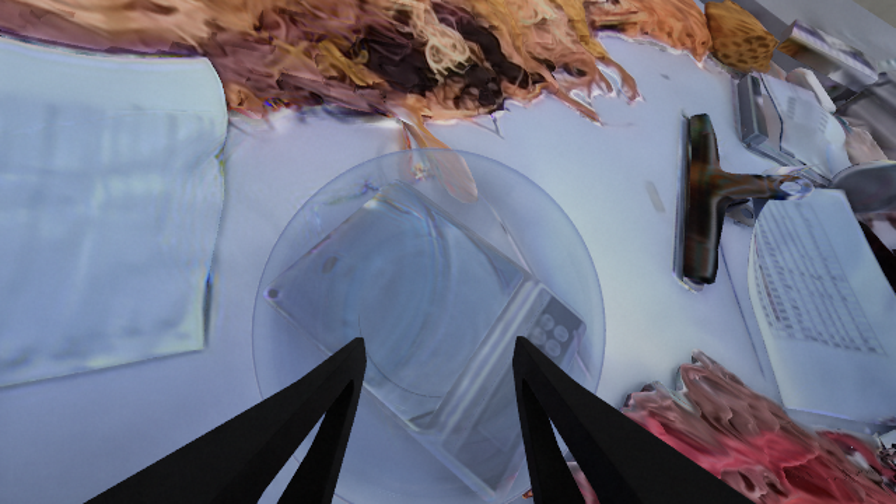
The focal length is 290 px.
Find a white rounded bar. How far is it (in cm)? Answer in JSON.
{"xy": [798, 79], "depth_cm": 54.1}
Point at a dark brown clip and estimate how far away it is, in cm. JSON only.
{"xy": [703, 216], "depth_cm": 33.9}
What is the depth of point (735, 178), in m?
0.35
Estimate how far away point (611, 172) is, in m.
0.37
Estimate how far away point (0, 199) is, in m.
0.23
